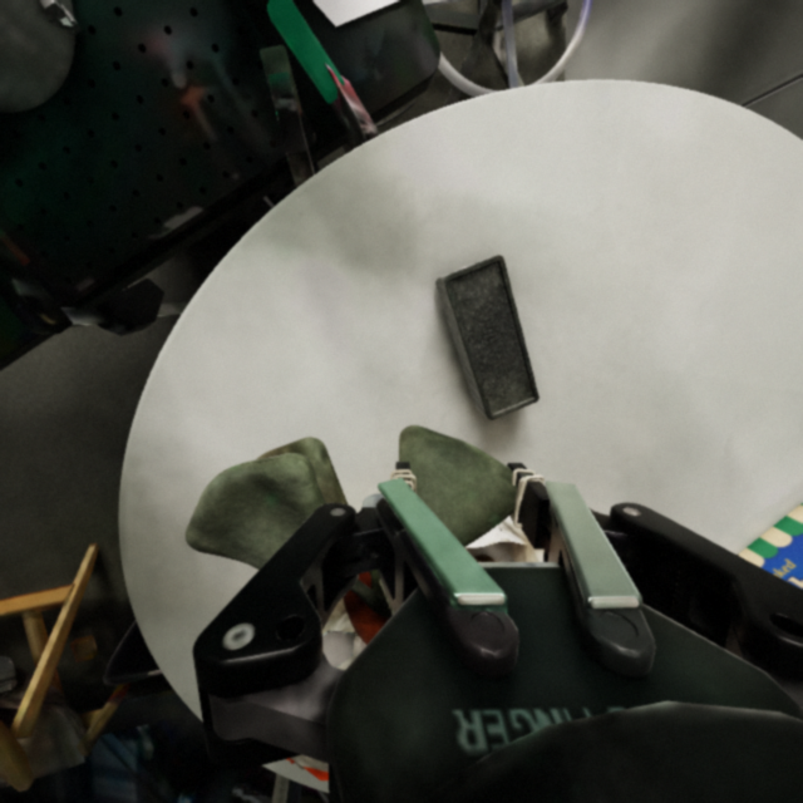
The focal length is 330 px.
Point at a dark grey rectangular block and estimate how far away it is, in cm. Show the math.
Pixel: (488, 374)
Endpoints: (467, 266), (514, 411)
Size in pixels = sqrt((514 - 467)**2 + (411 - 266)**2) = 152 px
True size ~ 12.5 cm
Depth = focal length * true size / size in pixels = 330 * 12.5 / 152 = 27.1 cm
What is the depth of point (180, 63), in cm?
27.4
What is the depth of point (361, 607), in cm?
17.2
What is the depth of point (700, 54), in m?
0.745
